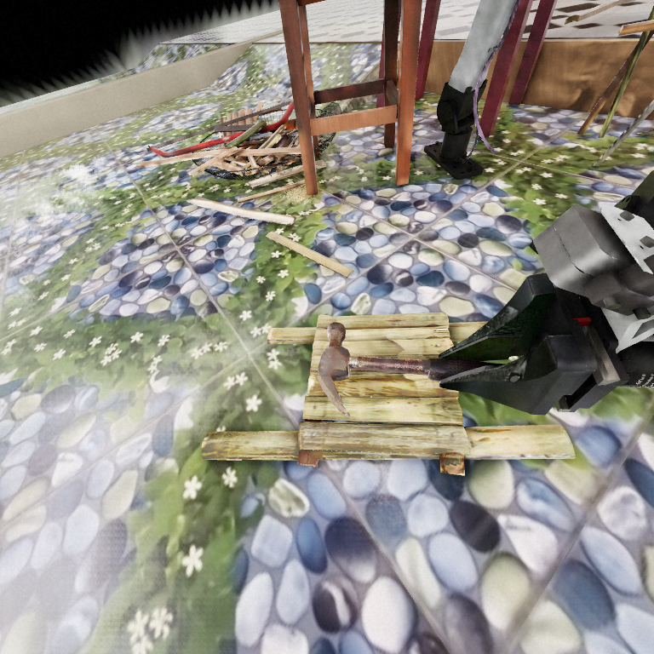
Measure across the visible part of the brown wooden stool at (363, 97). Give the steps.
True size ~ 24.5 cm
Opposite edges: (292, 97), (414, 97)
Size in the image = 414 - 292 = 122 px
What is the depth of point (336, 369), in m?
0.266
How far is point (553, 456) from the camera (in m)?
0.246
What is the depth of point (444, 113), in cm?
54.6
